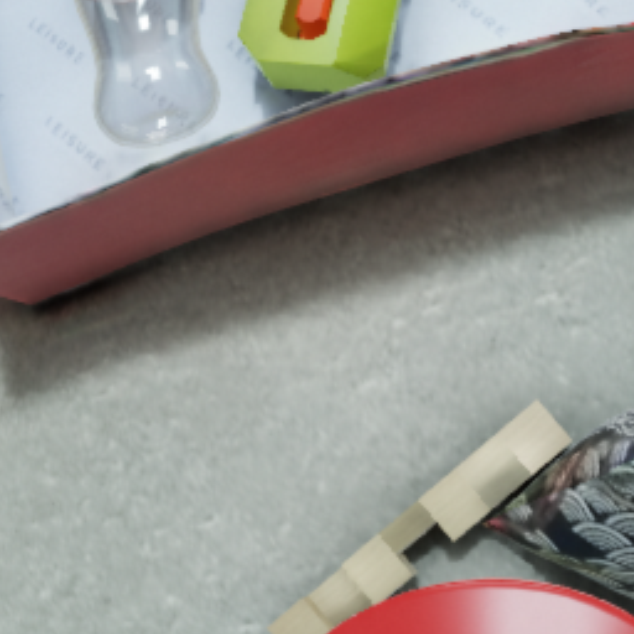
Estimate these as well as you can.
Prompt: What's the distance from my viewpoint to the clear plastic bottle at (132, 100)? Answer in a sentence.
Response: The clear plastic bottle at (132, 100) sits about 7.2 inches away.

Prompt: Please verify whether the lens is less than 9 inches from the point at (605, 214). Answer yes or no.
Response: Yes.

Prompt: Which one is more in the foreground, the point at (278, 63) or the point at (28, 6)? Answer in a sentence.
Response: That's the point at (278, 63).

